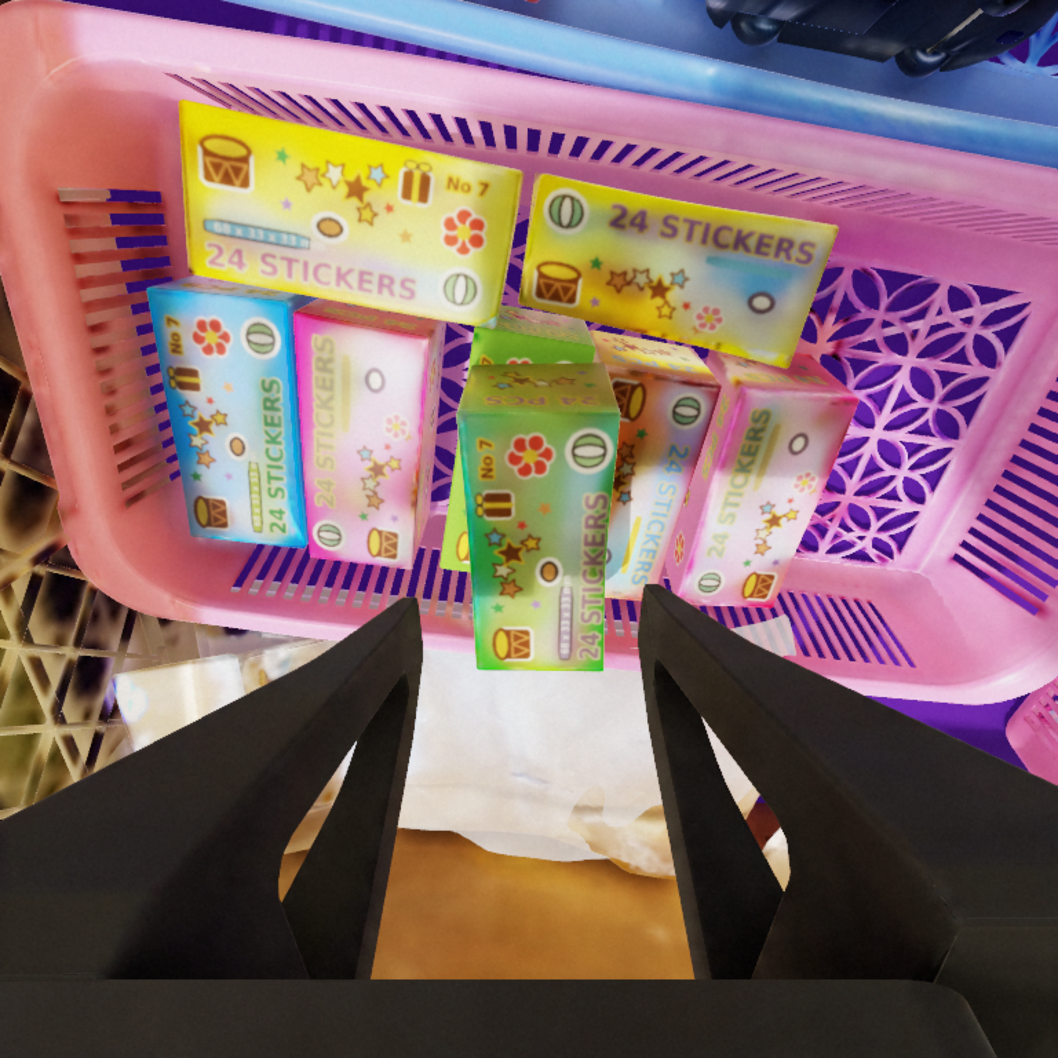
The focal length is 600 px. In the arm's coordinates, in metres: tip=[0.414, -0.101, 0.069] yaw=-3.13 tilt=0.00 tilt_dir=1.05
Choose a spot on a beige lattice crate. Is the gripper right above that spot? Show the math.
Beige lattice crate: pixel (171, 637)
Going straight down, the gripper lands at: (530, 570)
Error right in the picture ~ -0.123 m
Error up in the picture ~ -0.062 m
Picture right, in the arm's axes = (cos(yaw), sin(yaw)) = (cos(-3.13), sin(-3.13)) = (-1.000, -0.012)
Picture up, in the arm's axes = (-sin(yaw), cos(yaw)) = (0.012, -1.000)
Move = error right * picture right + error up * picture up = -0.123 * (-1.000, -0.012) + (-0.062) * (0.012, -1.000) = (0.122, 0.063) m
Target = tip + move = (0.414, -0.101) + (0.122, 0.063) = (0.536, -0.038) m
Length of the move = sqrt(0.122**2 + 0.063**2) = 0.137 m
Lined up (within 0.02 m)? 0.137 >= 0.02, so no
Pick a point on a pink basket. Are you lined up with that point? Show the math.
Pink basket: pixel (62, 77)
Going straight down, the gripper lands at: (530, 570)
Error right in the picture ~ -0.083 m
Error up in the picture ~ 0.088 m
Picture right, in the arm's axes = (cos(yaw), sin(yaw)) = (cos(-3.13), sin(-3.13)) = (-1.000, -0.012)
Picture up, in the arm's axes = (-sin(yaw), cos(yaw)) = (0.012, -1.000)
Move = error right * picture right + error up * picture up = -0.083 * (-1.000, -0.012) + 0.088 * (0.012, -1.000) = (0.084, -0.087) m
Target = tip + move = (0.414, -0.101) + (0.084, -0.087) = (0.498, -0.188) m
Length of the move = sqrt(0.084**2 + (-0.087)**2) = 0.121 m
Lined up (within 0.02 m)? 0.121 >= 0.02, so no
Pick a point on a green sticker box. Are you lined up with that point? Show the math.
Green sticker box: pixel (510, 444)
Going straight down, the gripper lands at: (530, 570)
Error right in the picture ~ -0.005 m
Error up in the picture ~ 0.029 m
Picture right, in the arm's axes = (cos(yaw), sin(yaw)) = (cos(-3.13), sin(-3.13)) = (-1.000, -0.012)
Picture up, in the arm's axes = (-sin(yaw), cos(yaw)) = (0.012, -1.000)
Move = error right * picture right + error up * picture up = -0.005 * (-1.000, -0.012) + 0.029 * (0.012, -1.000) = (0.005, -0.029) m
Target = tip + move = (0.414, -0.101) + (0.005, -0.029) = (0.419, -0.130) m
Length of the move = sqrt(0.005**2 + (-0.029)**2) = 0.029 m
Lined up (within 0.02 m)? 0.029 >= 0.02, so no
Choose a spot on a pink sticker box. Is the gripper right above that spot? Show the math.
Pink sticker box: pixel (358, 367)
Going straight down, the gripper lands at: (530, 570)
Error right in the picture ~ -0.041 m
Error up in the picture ~ 0.035 m
Picture right, in the arm's axes = (cos(yaw), sin(yaw)) = (cos(-3.13), sin(-3.13)) = (-1.000, -0.012)
Picture up, in the arm's axes = (-sin(yaw), cos(yaw)) = (0.012, -1.000)
Move = error right * picture right + error up * picture up = -0.041 * (-1.000, -0.012) + 0.035 * (0.012, -1.000) = (0.041, -0.035) m
Target = tip + move = (0.414, -0.101) + (0.041, -0.035) = (0.455, -0.136) m
Length of the move = sqrt(0.041**2 + (-0.035)**2) = 0.054 m
Lined up (within 0.02 m)? 0.054 >= 0.02, so no
